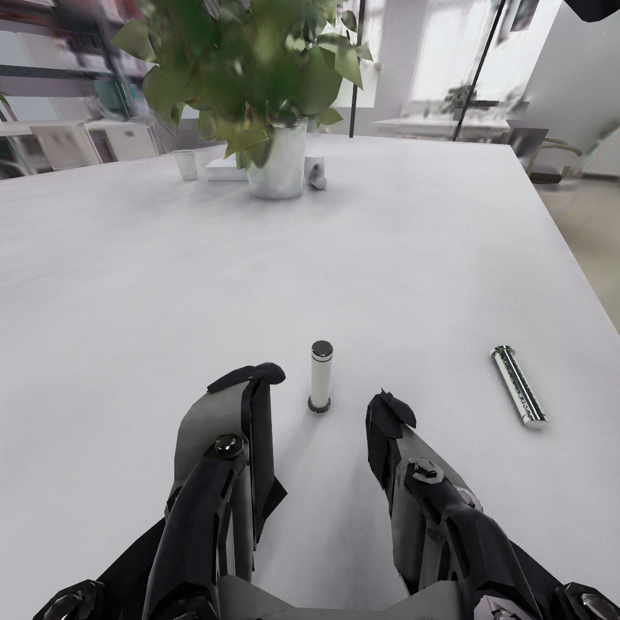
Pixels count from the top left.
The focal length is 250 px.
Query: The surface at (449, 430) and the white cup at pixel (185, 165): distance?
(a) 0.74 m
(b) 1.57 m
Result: (a)
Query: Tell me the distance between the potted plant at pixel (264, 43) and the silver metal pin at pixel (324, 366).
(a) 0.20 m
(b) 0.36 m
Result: (b)
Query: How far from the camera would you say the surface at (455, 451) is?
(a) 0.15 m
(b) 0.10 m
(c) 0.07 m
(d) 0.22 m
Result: (a)
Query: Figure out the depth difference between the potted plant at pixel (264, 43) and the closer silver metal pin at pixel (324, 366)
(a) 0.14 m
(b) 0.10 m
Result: (a)
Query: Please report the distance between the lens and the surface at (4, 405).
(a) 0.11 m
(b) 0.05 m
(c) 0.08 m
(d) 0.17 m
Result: (d)
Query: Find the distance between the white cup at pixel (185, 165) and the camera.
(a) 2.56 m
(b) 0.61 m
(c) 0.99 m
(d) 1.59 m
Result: (b)
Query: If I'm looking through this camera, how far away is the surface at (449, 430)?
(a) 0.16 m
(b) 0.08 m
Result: (a)
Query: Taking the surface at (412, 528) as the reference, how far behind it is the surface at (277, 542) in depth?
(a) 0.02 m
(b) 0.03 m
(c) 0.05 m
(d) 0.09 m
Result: (c)
